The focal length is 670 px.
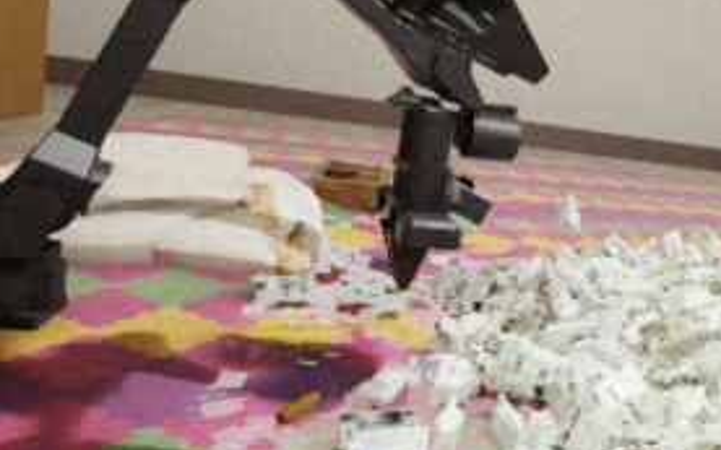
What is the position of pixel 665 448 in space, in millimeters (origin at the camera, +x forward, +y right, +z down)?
(424, 206, 152)

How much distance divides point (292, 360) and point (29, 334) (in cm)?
21.6

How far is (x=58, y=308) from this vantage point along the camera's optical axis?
706mm

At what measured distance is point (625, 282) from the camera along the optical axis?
0.609m

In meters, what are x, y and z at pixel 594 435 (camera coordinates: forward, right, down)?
(0.456, 0.168, 0.149)

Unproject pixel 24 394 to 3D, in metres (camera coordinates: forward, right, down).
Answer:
(0.568, -0.223, 0.116)

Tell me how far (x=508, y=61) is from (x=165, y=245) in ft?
2.029

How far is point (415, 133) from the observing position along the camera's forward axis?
709mm

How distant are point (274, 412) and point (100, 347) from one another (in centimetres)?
18.1

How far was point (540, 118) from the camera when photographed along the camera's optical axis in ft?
8.461

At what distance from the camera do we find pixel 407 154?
2.357 feet

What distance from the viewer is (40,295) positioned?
673 mm

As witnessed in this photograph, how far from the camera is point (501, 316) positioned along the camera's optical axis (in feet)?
2.243

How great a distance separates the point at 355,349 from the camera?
0.663 m

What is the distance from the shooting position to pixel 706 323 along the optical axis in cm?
50.5
